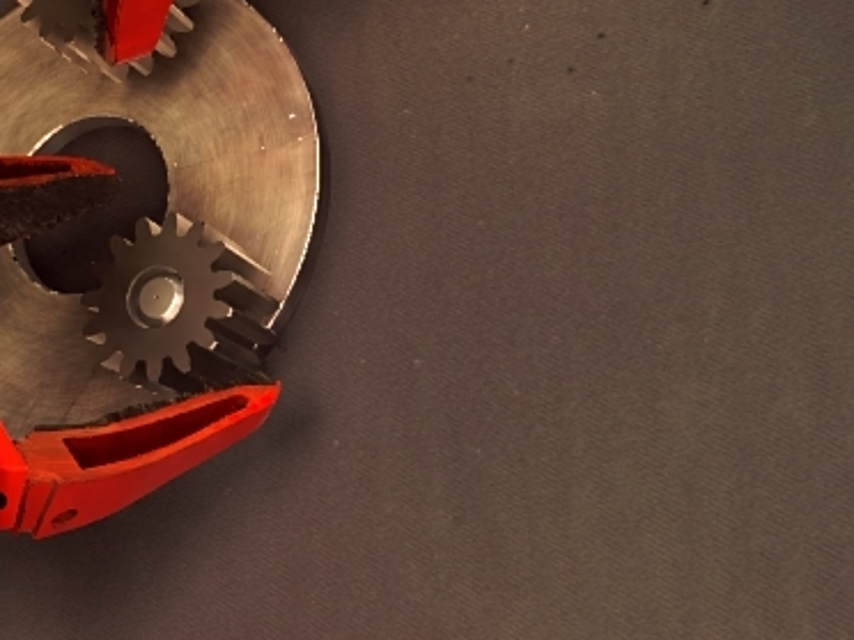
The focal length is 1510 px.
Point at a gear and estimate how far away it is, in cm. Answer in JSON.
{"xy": [127, 347], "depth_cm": 36.0}
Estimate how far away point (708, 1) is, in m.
0.360
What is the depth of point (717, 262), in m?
0.345
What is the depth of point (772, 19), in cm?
35.2
